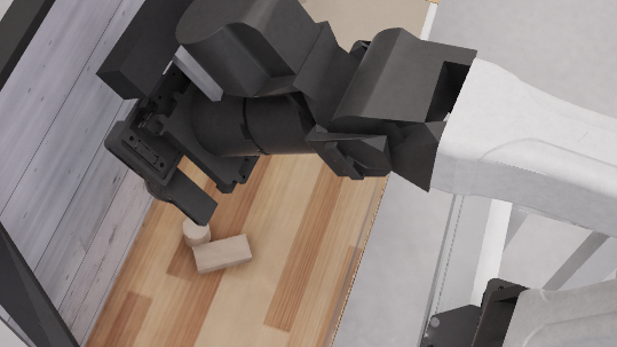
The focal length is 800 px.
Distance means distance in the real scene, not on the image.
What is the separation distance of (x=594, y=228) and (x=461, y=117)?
9.9 centimetres

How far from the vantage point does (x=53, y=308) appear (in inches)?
23.24

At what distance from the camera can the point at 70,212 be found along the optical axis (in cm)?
68.0

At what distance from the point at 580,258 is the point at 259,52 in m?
0.767

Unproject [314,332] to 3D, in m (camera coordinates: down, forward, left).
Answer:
(0.167, 0.842, -0.006)

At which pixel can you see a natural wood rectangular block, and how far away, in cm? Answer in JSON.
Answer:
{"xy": [230, 254], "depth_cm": 86.3}

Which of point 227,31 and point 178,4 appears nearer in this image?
point 227,31

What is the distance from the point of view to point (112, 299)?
33.49 inches

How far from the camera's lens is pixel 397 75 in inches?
17.47

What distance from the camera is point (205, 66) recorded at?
1.531 feet

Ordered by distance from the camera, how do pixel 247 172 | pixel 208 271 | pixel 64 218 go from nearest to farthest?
pixel 247 172 → pixel 64 218 → pixel 208 271

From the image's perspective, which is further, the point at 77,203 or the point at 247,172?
the point at 77,203

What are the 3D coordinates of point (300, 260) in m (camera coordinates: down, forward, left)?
(0.095, 0.878, 0.009)

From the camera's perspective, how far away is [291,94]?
469 mm

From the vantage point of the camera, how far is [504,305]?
684 mm

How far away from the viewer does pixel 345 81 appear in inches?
18.93

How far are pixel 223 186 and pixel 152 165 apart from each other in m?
0.056

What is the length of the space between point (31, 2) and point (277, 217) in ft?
1.432
